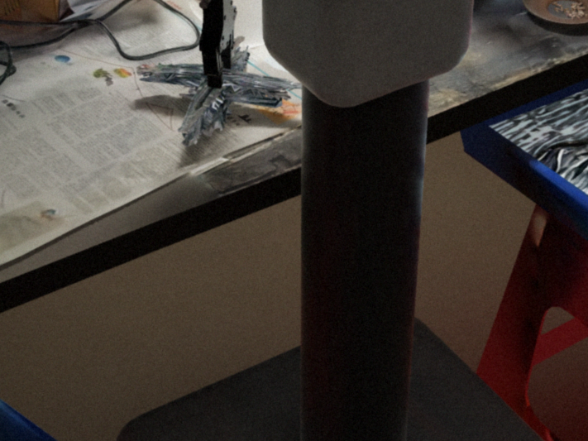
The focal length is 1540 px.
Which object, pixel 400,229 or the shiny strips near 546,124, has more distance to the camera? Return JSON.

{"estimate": "shiny strips near 546,124"}

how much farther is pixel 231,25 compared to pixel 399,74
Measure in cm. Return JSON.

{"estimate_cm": 39}

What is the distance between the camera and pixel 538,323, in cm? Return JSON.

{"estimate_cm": 210}

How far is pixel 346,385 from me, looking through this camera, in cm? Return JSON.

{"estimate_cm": 174}

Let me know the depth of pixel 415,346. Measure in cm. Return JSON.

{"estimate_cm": 209}

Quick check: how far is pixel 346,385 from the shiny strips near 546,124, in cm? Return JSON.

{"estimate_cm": 53}

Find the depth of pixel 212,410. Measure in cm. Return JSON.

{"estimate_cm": 199}

